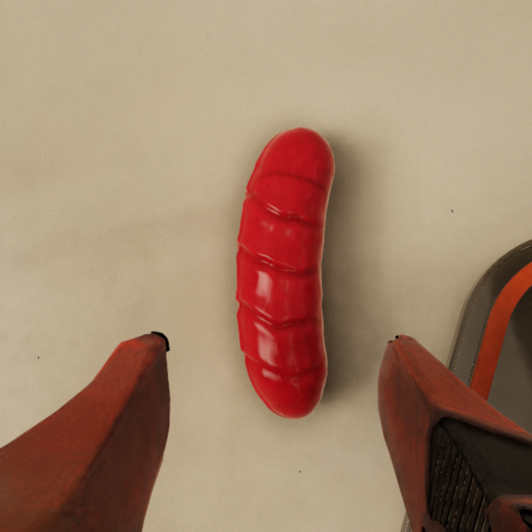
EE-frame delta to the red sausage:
right by 0.003 metres / up by 0.003 metres / forward by 0.042 metres
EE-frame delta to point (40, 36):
left by 0.090 metres / up by 0.069 metres / forward by 0.117 metres
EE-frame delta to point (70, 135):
left by 0.077 metres / up by 0.035 metres / forward by 0.096 metres
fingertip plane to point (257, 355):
0.034 metres
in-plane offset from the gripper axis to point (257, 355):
left by 0.006 metres / down by 0.019 metres
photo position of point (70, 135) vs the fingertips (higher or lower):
higher
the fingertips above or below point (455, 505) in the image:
above
